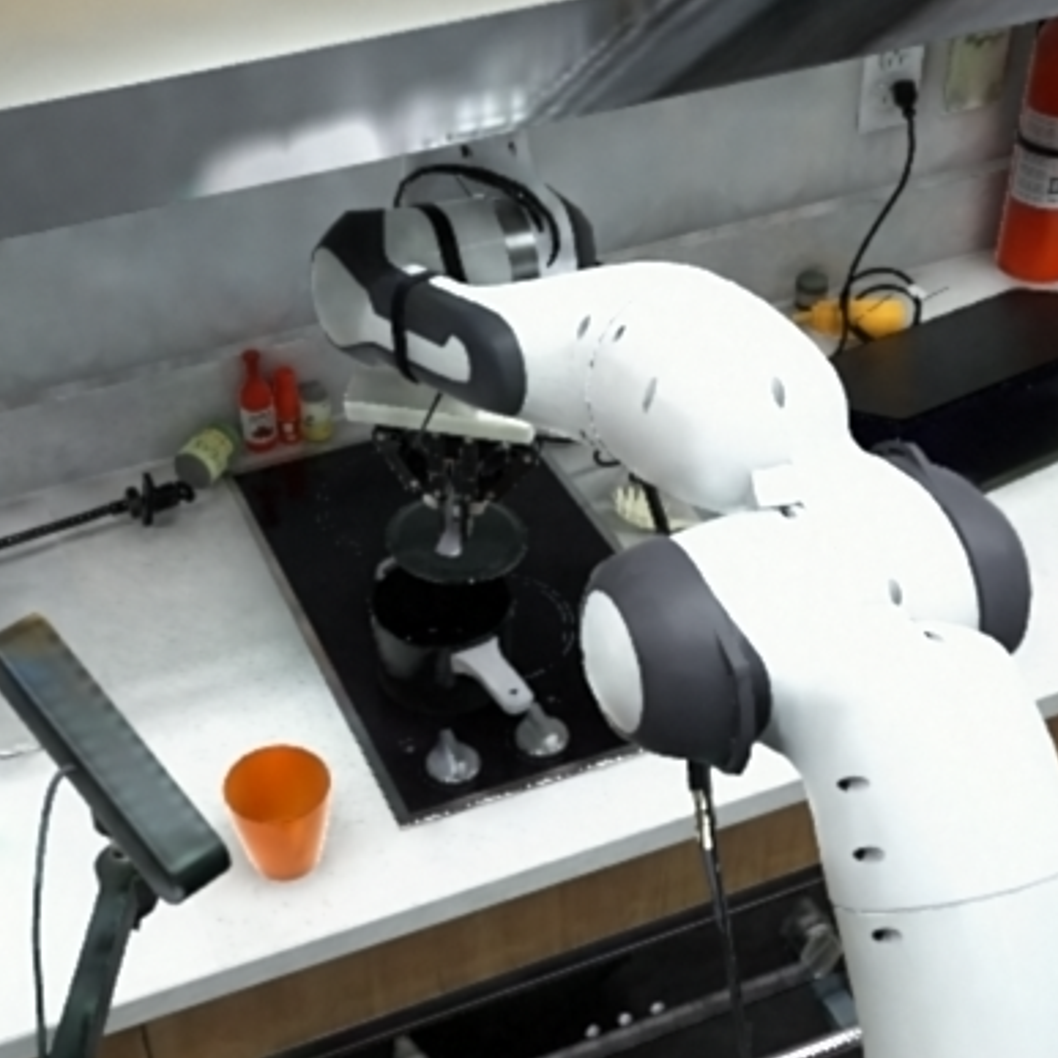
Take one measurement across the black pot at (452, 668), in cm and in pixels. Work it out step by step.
Physical size ~ 11.0 cm
Edge pixels: (375, 647), (510, 626)
Size in pixels = sqrt((510 - 375)**2 + (647 - 626)**2) = 137 px
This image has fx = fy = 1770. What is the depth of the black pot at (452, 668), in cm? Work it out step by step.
Distance from the camera = focal length * physical size / size in pixels = 1770 * 11.0 / 137 = 142.1 cm
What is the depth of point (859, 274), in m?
1.833
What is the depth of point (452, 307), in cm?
98.5
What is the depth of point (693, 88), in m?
1.013
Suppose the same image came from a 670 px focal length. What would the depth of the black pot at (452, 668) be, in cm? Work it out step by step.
Distance from the camera = focal length * physical size / size in pixels = 670 * 11.0 / 137 = 53.8 cm
